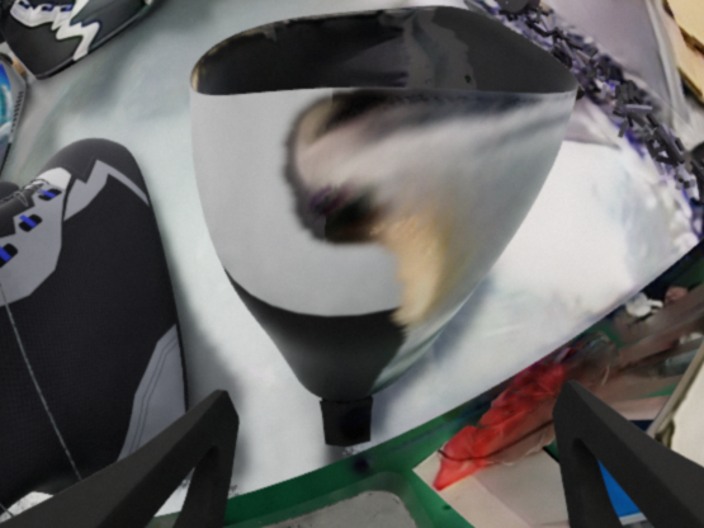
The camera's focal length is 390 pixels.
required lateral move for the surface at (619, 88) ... right
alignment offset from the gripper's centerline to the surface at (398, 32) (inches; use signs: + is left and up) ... (-0.1, 3.7)
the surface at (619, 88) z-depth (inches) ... 7.8
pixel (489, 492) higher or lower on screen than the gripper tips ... lower
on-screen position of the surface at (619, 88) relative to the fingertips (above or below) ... above
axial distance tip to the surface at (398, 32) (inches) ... 8.5
